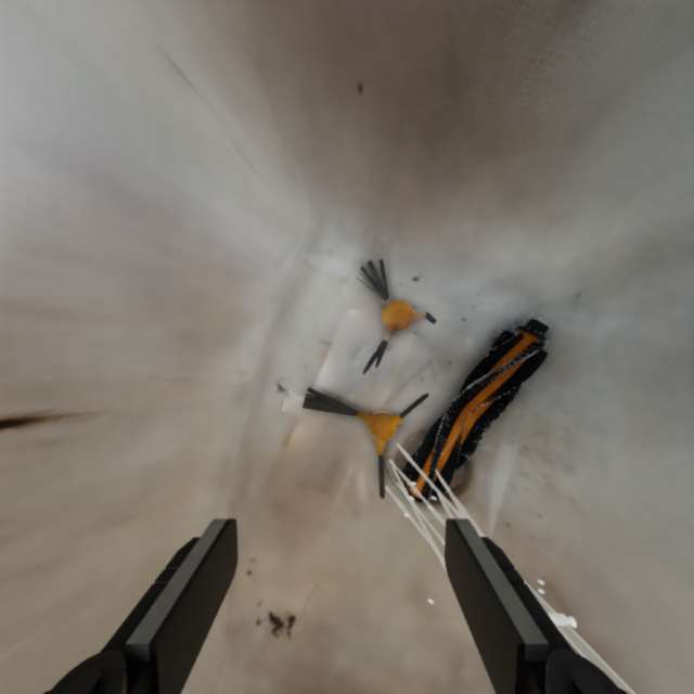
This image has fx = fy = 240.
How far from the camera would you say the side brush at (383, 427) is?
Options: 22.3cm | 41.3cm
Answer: 22.3cm
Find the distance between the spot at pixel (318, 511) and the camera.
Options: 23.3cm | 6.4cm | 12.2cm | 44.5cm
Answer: 23.3cm
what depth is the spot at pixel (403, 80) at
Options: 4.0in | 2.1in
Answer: 4.0in
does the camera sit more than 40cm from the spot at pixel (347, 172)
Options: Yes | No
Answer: No
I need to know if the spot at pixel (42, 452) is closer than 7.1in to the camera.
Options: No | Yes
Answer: Yes
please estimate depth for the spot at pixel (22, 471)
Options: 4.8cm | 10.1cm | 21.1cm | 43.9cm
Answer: 10.1cm
